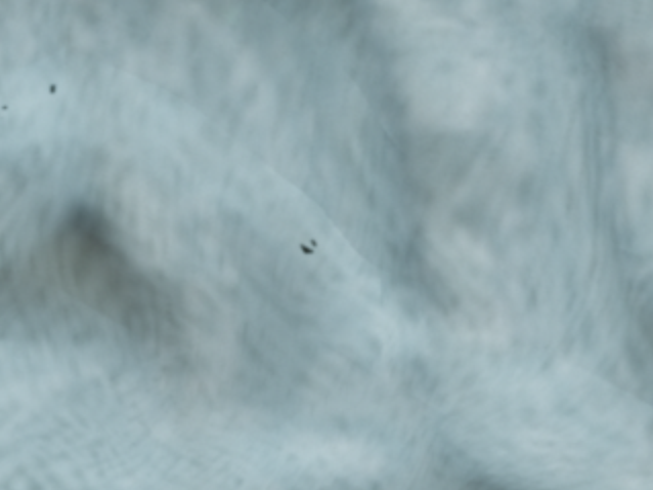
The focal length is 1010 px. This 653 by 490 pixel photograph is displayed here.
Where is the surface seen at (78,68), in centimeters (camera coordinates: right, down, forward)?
(-2.9, -2.1, 11.6)

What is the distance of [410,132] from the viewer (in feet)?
0.44

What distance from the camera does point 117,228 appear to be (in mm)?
133

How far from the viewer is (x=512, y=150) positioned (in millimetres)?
134

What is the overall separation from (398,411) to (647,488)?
40 millimetres

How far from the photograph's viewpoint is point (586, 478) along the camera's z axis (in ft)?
0.51

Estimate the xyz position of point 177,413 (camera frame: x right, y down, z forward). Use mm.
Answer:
(-20, 22, 132)

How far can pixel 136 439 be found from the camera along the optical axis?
13.4 cm

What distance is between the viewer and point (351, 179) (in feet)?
0.41

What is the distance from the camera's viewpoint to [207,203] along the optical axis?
127mm

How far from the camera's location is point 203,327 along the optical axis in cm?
12.9

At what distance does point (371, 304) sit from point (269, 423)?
0.067 ft

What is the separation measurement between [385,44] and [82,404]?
0.201 ft
